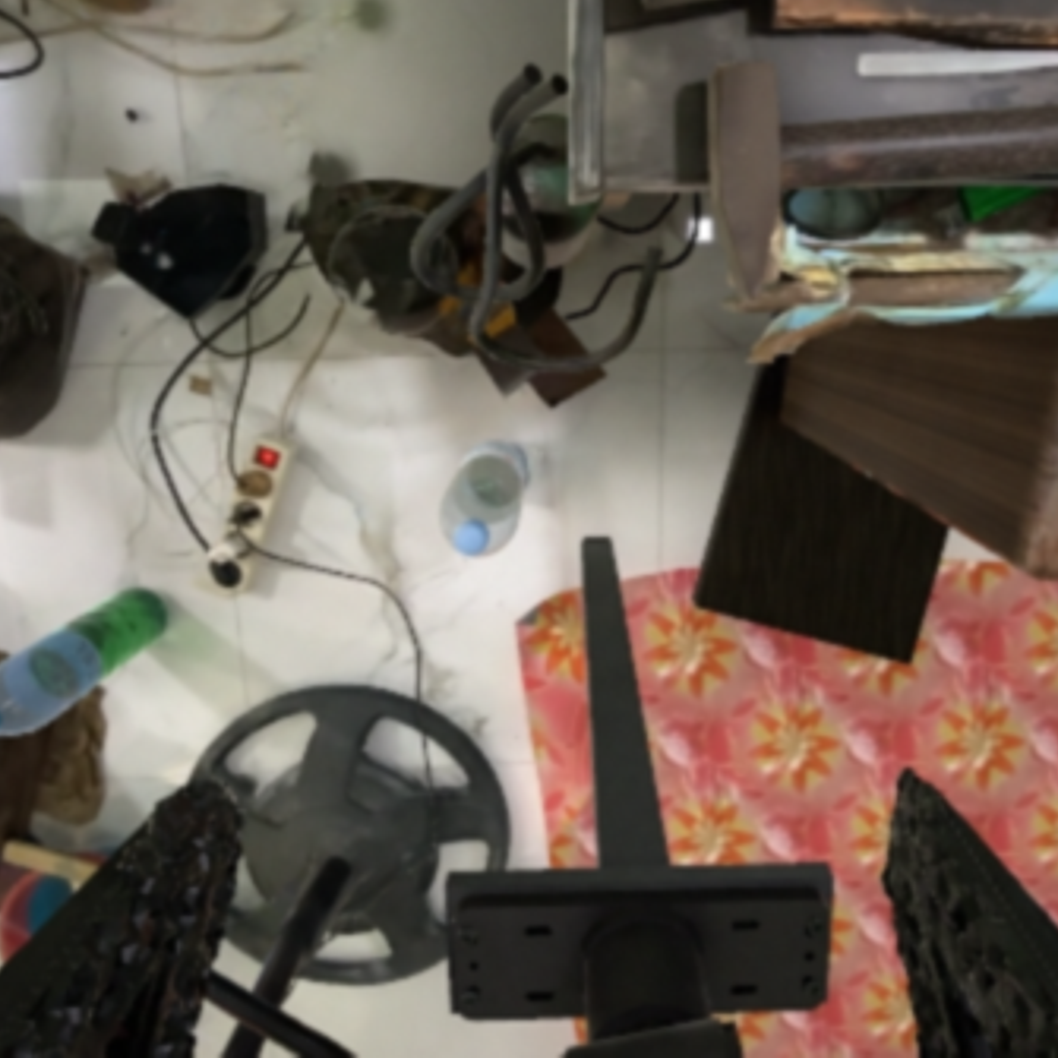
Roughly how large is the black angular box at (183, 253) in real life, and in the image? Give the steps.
Physical size ≈ 18.3 cm
Endpoints: (117, 265), (267, 240)
Size in pixels = √((267 − 117)² + (265 − 240)²) = 152 px
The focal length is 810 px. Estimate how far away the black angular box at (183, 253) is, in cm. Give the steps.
Depth = focal length × physical size / size in pixels = 810 × 18.3 / 152 = 97.5 cm
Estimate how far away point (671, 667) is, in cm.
115.7
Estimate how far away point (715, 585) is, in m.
1.095
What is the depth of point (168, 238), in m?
0.982
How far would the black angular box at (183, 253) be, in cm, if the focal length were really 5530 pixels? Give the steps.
Depth = focal length × physical size / size in pixels = 5530 × 18.3 / 152 = 665.8 cm
